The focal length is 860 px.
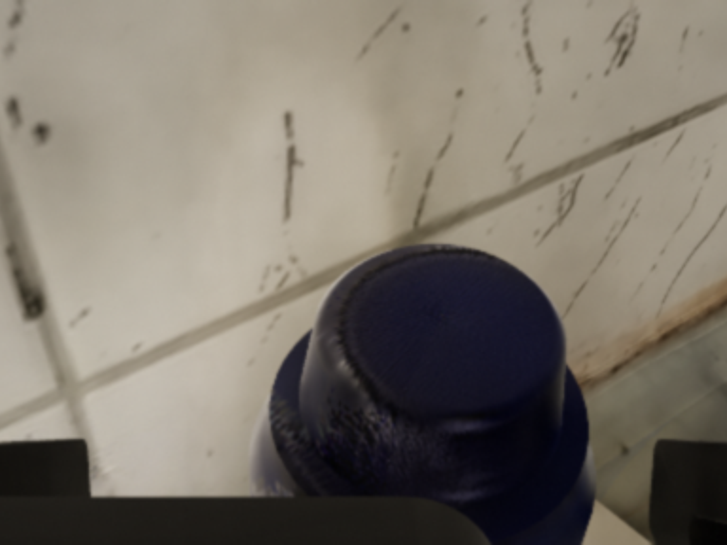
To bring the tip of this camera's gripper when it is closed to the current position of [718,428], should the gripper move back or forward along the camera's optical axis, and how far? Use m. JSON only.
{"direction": "forward", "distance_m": 0.265}

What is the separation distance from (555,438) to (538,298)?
1.8cm

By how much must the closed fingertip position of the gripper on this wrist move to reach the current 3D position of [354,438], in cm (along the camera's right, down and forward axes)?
(-0.2, -1.2, -2.9)

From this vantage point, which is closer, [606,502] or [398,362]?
[398,362]

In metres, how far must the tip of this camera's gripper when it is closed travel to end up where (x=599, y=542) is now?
0.239

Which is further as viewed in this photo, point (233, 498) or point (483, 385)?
point (483, 385)

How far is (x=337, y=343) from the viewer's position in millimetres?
103

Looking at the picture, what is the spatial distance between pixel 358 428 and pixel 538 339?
24 mm

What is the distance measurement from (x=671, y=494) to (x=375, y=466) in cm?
4.8

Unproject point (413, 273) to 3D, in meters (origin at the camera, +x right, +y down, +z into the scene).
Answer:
(0.007, 0.000, 0.112)

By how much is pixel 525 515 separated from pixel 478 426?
16 mm

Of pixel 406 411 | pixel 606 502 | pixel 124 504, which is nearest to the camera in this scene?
pixel 124 504

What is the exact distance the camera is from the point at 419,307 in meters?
0.108

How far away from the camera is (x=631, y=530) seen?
0.345 meters

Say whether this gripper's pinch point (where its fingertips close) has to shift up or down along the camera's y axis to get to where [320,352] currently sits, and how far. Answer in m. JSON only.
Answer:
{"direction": "up", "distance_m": 0.022}

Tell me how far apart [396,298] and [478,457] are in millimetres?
22

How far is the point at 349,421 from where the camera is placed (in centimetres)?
10.2

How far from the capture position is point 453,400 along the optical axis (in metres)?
0.097

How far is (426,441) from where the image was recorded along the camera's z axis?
9.8cm

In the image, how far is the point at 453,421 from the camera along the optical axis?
0.317 feet

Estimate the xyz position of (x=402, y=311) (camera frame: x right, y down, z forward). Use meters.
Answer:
(0.005, 0.005, 0.107)

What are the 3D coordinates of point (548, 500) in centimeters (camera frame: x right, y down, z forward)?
(2.3, 2.8, 10.7)

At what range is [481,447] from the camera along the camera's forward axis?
0.099 m

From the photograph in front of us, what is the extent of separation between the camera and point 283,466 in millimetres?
110

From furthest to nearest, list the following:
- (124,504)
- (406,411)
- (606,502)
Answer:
(606,502), (406,411), (124,504)
